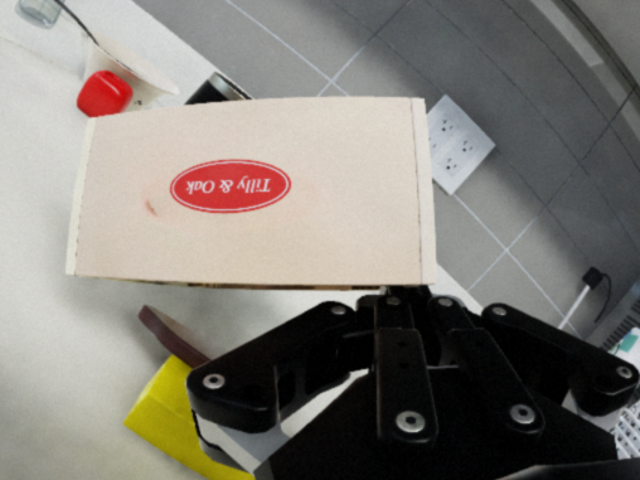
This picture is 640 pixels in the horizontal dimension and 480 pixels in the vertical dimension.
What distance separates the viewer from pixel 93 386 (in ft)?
0.436

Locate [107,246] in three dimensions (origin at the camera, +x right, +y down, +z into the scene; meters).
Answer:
(-0.073, 0.003, 0.115)

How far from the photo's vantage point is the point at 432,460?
0.063 m

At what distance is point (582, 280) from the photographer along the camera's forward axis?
0.575 metres

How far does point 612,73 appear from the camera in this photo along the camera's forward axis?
48.5 centimetres

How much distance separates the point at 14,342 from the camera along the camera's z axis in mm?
114

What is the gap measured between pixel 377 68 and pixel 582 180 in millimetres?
409

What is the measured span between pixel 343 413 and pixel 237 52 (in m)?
0.589

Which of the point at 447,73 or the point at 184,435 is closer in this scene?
the point at 184,435

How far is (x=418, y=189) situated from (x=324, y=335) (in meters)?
0.053

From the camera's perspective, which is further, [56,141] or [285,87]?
[285,87]

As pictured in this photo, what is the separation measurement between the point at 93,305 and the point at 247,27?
521 mm

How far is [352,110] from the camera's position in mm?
117

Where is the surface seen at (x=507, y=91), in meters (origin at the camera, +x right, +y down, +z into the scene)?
(0.303, -0.239, 0.519)

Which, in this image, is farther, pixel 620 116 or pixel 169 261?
pixel 620 116

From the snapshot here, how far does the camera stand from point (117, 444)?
0.394ft

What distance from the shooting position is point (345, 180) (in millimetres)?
114
